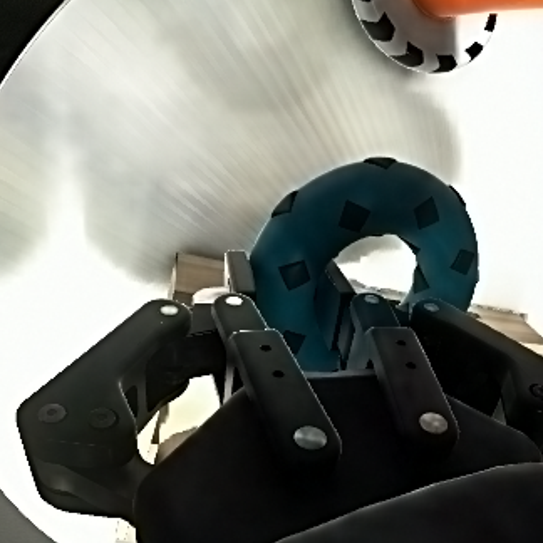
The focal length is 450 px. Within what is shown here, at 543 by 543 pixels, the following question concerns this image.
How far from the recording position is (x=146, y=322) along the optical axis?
110 mm

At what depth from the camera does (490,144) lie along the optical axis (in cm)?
28.8

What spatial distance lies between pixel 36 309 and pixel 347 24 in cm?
28.2

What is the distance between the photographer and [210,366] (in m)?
0.12

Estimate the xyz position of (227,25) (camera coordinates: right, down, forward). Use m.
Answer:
(-0.022, -0.139, 0.227)

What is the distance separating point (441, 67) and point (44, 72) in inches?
9.34

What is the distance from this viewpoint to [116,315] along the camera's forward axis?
29.6 cm

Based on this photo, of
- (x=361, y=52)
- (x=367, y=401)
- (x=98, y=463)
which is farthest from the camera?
(x=361, y=52)

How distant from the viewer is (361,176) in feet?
0.47

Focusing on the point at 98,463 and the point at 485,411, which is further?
the point at 485,411

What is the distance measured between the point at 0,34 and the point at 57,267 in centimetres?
120.3

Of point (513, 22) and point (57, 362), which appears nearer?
point (513, 22)

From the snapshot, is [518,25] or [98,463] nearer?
[98,463]

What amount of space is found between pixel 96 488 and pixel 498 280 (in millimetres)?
348

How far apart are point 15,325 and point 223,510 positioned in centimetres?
28.5

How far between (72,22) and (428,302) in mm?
233

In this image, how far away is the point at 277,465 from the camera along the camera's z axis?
7.4cm

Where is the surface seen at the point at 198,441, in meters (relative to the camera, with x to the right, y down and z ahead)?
(-0.013, 0.032, 0.080)

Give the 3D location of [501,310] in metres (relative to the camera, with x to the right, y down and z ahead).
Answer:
(0.202, 0.038, 0.357)

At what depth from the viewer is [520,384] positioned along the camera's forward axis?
9.7 cm

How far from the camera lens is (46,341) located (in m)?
0.30

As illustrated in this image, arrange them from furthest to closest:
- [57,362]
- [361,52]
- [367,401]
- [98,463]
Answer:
1. [57,362]
2. [361,52]
3. [367,401]
4. [98,463]

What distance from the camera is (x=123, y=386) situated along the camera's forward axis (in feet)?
0.30
